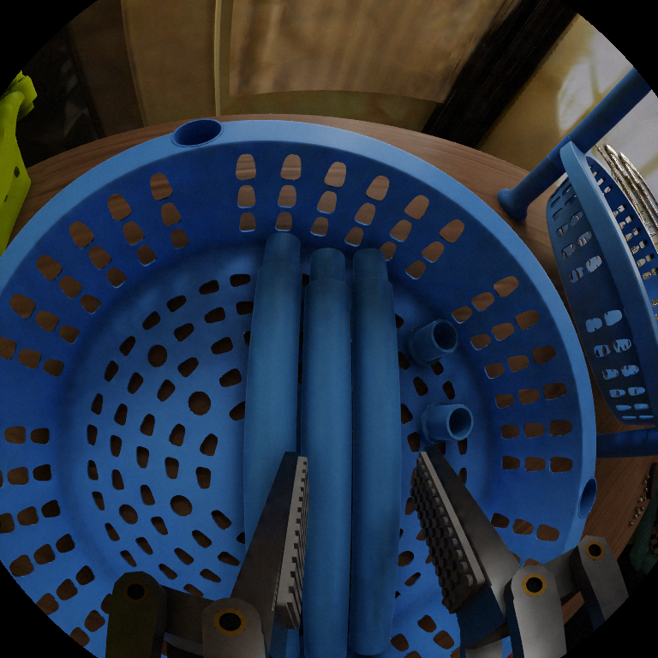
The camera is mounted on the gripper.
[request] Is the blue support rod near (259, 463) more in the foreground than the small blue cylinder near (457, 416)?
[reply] Yes.
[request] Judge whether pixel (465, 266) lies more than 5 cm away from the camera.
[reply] Yes.
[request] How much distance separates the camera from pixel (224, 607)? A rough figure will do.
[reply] It's roughly 3 cm from the lens.
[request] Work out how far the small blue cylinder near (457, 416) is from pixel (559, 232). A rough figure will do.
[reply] About 19 cm apart.
